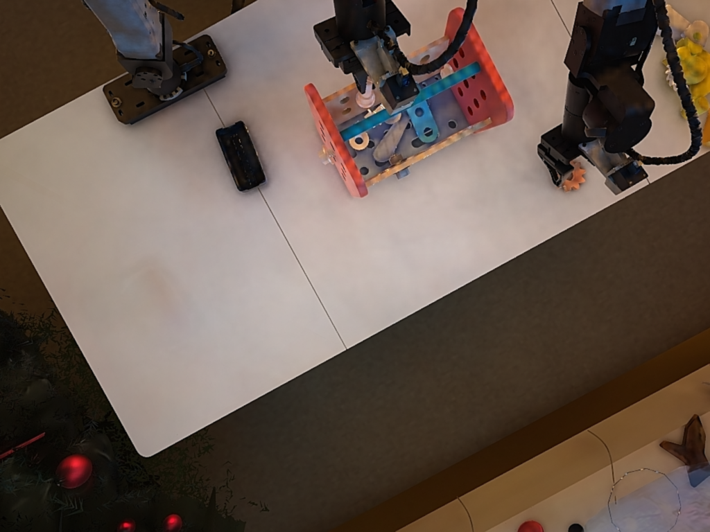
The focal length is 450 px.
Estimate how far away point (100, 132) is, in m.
0.77
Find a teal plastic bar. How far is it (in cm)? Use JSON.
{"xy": [427, 113], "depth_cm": 74.5}
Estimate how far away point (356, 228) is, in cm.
77.4
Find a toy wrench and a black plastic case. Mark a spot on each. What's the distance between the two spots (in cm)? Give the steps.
Toy wrench: at (392, 138), depth ≈ 75.1 cm
Black plastic case: at (246, 161), depth ≈ 76.8 cm
Offset in the image plane ≈ 25.0 cm
Depth offset = 76.8 - 75.1 = 1.7 cm
Distance = √(offset in the image plane² + depth offset²) = √(25.0² + 1.7²) = 25.1 cm
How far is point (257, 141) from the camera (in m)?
0.77
